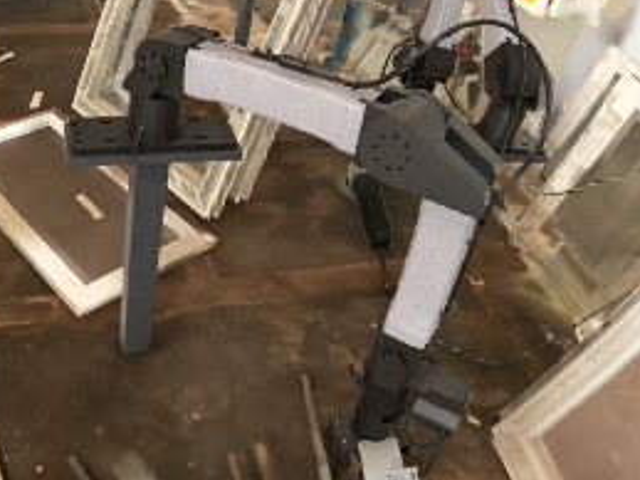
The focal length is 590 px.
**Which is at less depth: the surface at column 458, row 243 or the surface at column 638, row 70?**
The surface at column 458, row 243, it seems.

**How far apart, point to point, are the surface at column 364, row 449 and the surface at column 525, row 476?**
Just about 0.363 m.

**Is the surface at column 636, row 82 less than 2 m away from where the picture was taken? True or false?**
True

